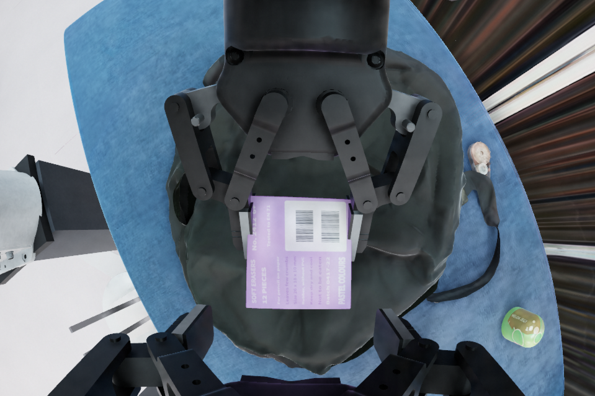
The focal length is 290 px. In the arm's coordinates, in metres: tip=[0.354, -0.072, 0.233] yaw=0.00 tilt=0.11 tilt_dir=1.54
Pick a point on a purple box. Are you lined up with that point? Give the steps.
Purple box: pixel (296, 258)
Going straight down, the gripper lands at: (295, 273)
Gap right in the picture ≈ 0.001 m
Gap up in the picture ≈ 0.031 m
Picture right, in the arm's axes = (cos(yaw), sin(yaw)) = (cos(0.00), sin(0.00)) = (1.000, 0.000)
Picture up, in the arm's axes = (-sin(yaw), cos(yaw)) = (0.000, 1.000)
Move = gap right * picture right + gap up * picture up = 0.001 * (1.000, 0.000) + 0.031 * (0.000, 1.000) = (0.001, 0.031) m
New position = tip + move = (0.354, -0.072) + (0.001, 0.031) = (0.355, -0.041) m
Distance to move = sqrt(0.001^2 + 0.031^2) = 0.031 m
Lined up (within 0.02 m)? 0.031 >= 0.02, so no
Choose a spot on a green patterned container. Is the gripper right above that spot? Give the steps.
Green patterned container: pixel (510, 319)
Going straight down, the gripper lands at: (295, 273)
Gap right in the picture ≈ 0.327 m
Gap up in the picture ≈ -0.083 m
Picture right, in the arm's axes = (cos(yaw), sin(yaw)) = (cos(0.00), sin(0.00)) = (1.000, 0.000)
Picture up, in the arm's axes = (-sin(yaw), cos(yaw)) = (0.000, 1.000)
Move = gap right * picture right + gap up * picture up = 0.327 * (1.000, 0.000) + (-0.083) * (0.000, 1.000) = (0.327, -0.083) m
New position = tip + move = (0.354, -0.072) + (0.327, -0.083) = (0.681, -0.155) m
Distance to move = sqrt(0.327^2 + (-0.083)^2) = 0.337 m
Lined up (within 0.02 m)? 0.337 >= 0.02, so no
